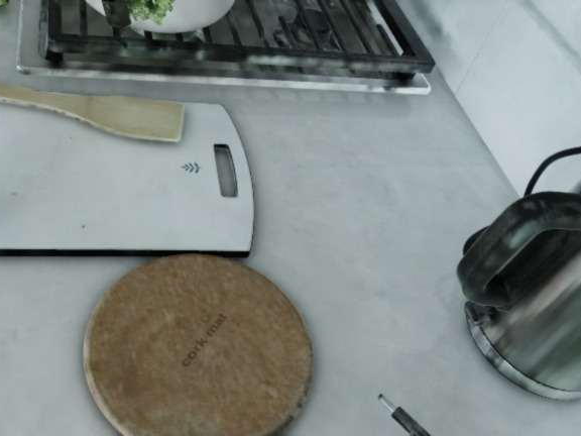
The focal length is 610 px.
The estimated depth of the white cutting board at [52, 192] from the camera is 0.55 meters.
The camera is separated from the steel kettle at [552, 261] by 0.48 meters.
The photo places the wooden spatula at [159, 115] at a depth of 0.64 meters.
